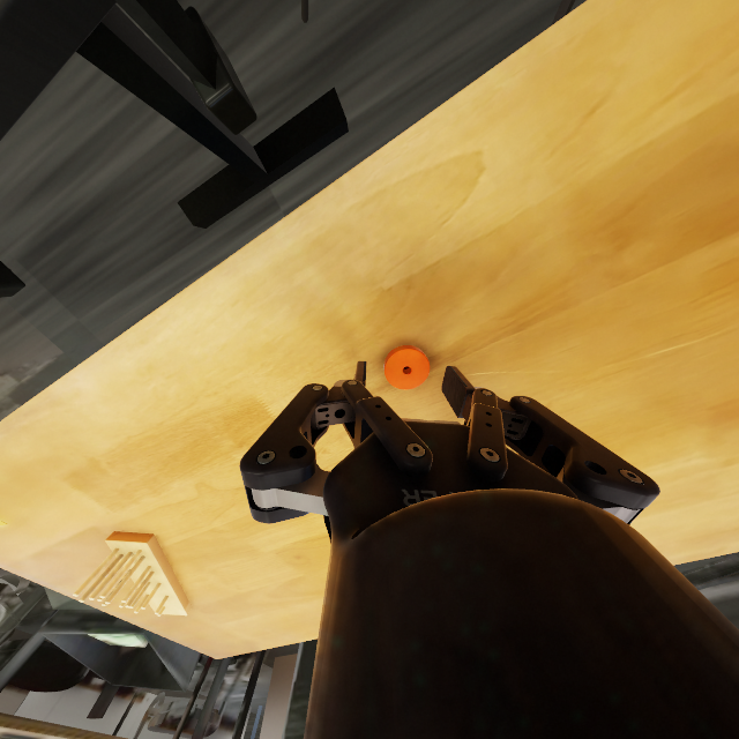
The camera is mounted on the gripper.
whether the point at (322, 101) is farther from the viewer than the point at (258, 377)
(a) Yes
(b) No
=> a
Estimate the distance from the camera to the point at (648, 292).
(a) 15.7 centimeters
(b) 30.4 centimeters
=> a
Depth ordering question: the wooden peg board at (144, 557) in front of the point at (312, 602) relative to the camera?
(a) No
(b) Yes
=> b
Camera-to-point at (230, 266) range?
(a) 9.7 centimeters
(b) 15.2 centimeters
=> b
